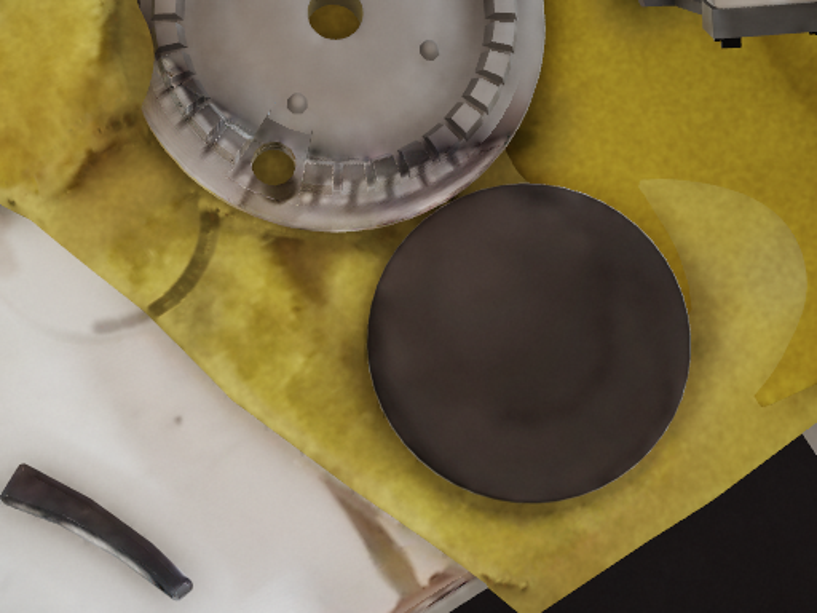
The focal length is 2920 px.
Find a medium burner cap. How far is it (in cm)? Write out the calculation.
Position in the image: (544, 379)
Edges: (367, 344), (690, 344)
Apparent size = 690 - 367 = 323 px
Real size ≈ 7.6 cm
Depth = focal length · real size / apparent size = 2920 · 7.6 / 323 = 68.7 cm
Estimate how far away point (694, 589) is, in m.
1.531
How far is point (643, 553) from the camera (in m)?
1.533
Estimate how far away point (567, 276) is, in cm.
68.3
